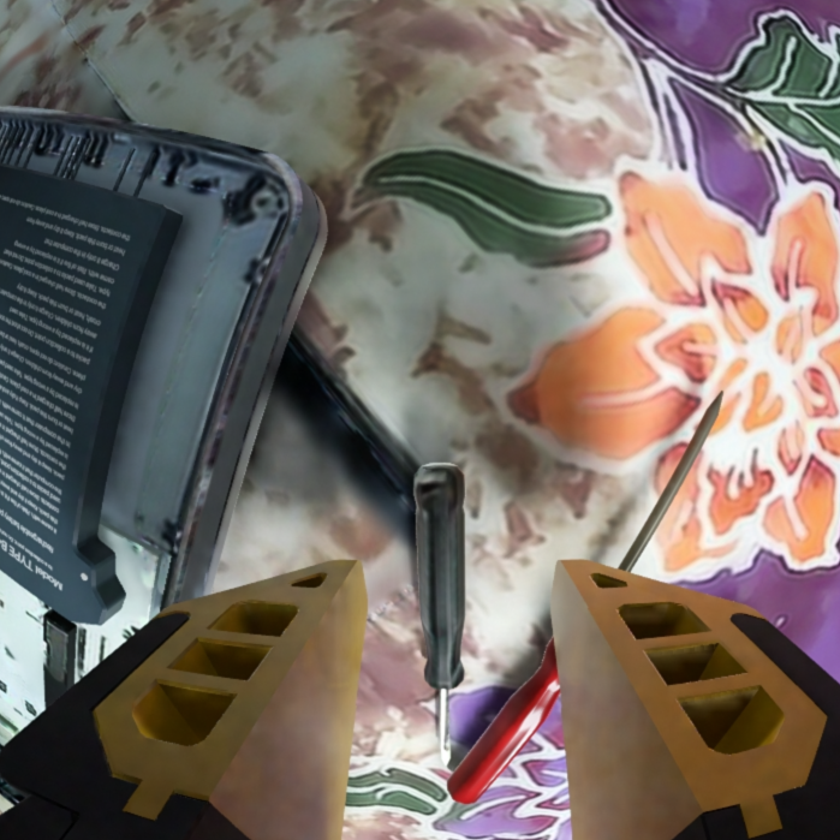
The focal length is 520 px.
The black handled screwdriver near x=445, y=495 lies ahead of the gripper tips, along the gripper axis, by 1.0 centimeters.
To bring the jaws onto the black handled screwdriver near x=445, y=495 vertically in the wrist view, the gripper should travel 1.3 centimeters up.
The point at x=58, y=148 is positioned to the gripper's left.
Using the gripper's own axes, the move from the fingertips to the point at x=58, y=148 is 8.8 centimeters left, 8.7 centimeters up and 2.9 centimeters forward.
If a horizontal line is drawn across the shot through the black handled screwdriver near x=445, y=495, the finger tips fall below it.
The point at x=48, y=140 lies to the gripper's left.
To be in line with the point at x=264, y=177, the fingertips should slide 3.4 centimeters left.
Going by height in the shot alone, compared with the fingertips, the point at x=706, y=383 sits higher.
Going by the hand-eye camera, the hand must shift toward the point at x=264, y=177 up.
